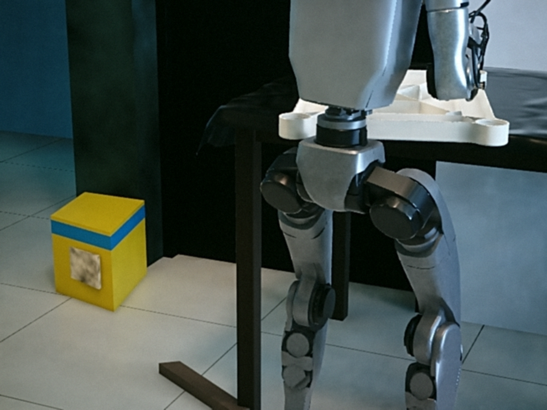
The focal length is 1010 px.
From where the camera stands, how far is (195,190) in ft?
10.795

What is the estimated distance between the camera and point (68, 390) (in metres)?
2.482

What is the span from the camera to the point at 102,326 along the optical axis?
111.94 inches

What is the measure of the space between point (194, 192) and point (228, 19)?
58.1 cm

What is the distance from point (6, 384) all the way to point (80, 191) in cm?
90.0

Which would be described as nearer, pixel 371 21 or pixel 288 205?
pixel 371 21

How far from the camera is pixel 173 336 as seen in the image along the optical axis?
2782mm

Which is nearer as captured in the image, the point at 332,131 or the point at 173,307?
the point at 332,131

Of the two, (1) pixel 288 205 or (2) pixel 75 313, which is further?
(2) pixel 75 313

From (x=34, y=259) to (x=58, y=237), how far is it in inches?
15.13

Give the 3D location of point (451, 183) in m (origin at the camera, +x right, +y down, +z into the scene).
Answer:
(0.491, -0.060, 2.787)

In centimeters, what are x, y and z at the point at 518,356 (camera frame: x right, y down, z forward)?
(64.7, 40.2, 266.9)

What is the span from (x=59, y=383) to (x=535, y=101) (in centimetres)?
133.1

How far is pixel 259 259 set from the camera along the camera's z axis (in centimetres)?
225.2

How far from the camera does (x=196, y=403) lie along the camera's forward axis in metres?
2.420

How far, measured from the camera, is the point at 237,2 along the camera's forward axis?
3.047 metres

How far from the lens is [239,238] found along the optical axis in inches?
87.39

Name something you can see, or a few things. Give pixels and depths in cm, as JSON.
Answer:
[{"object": "yellow carton", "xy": [104, 246], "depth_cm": 288.9}, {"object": "dark brown bar", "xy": [191, 381], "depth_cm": 246.2}]
